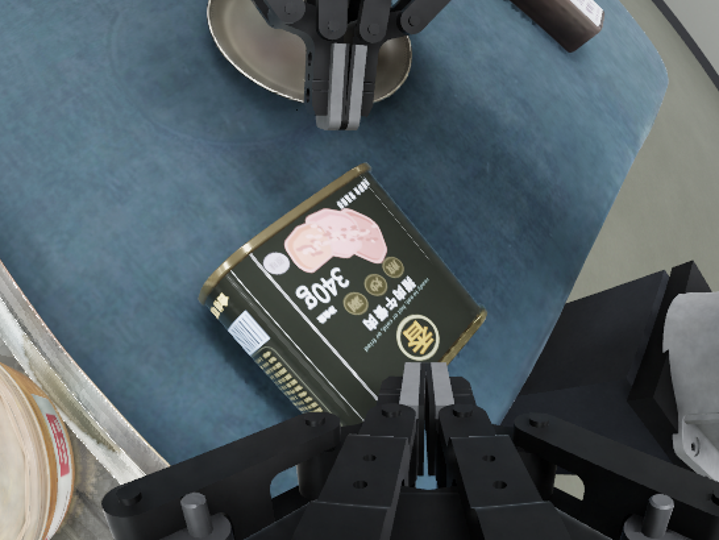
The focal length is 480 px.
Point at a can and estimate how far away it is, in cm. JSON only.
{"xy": [345, 248], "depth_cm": 19.2}
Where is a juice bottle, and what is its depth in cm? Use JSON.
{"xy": [540, 3], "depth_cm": 39.0}
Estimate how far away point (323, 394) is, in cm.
18.0
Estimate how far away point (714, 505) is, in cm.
7.3
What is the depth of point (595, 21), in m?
0.387
